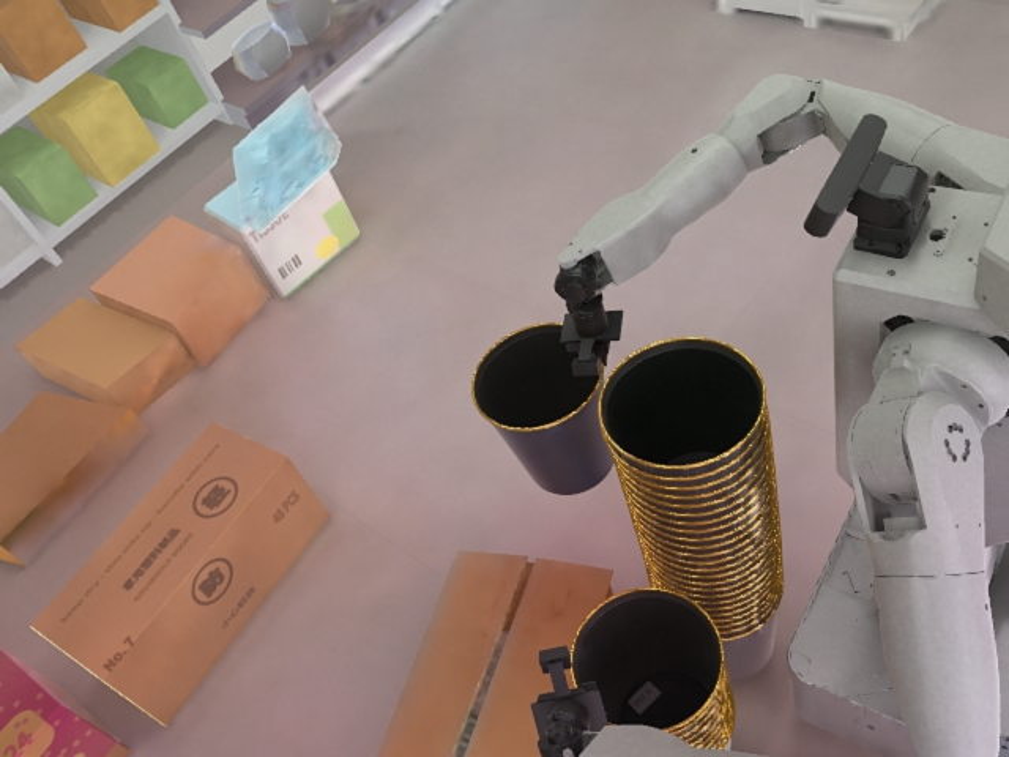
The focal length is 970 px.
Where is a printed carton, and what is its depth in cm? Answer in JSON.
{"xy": [180, 604], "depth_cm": 218.4}
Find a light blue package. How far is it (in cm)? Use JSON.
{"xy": [276, 152], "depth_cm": 271.0}
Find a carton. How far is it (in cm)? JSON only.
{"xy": [188, 287], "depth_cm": 297.0}
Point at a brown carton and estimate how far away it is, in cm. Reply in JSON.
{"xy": [63, 462], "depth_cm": 275.5}
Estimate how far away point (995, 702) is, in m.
1.018
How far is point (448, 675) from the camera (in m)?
1.950
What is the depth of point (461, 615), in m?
2.037
